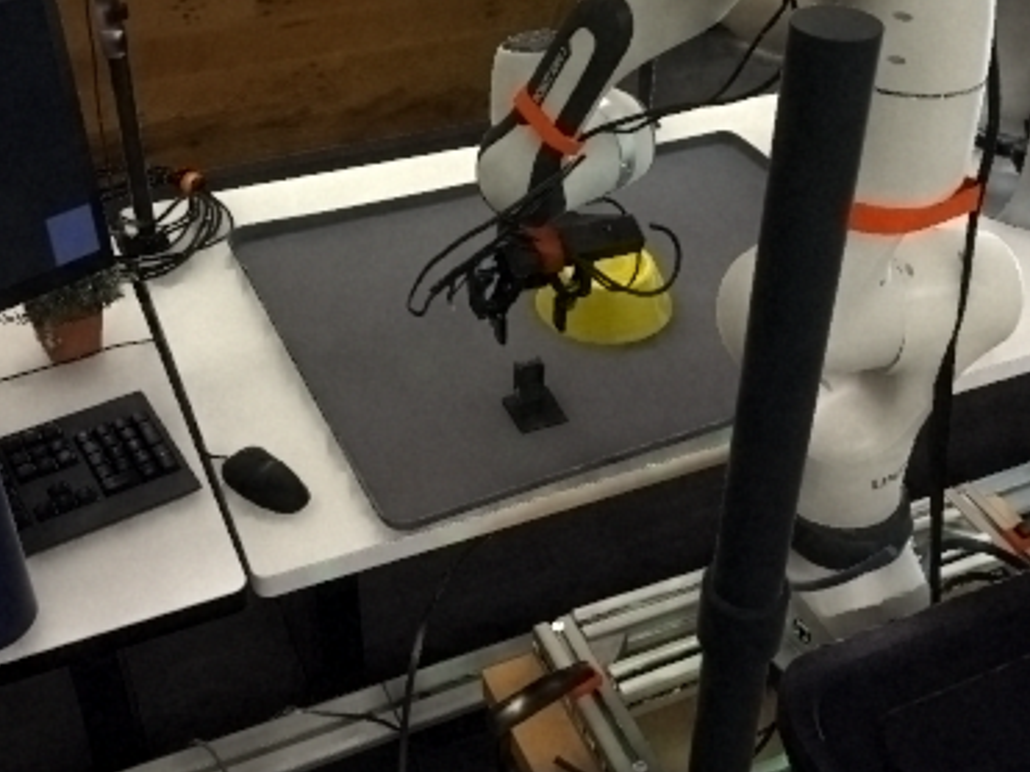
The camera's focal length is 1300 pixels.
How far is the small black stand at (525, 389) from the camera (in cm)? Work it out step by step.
Real size ~ 8.1 cm
Endpoints: (513, 361), (542, 427)
Size in the image = sqrt((542 - 513)**2 + (427 - 361)**2) = 72 px
Distance from the camera = focal length * real size / size in the image = 1300 * 8.1 / 72 = 146.2 cm
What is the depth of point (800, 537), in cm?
111.8
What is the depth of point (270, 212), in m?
1.83
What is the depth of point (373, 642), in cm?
215.4
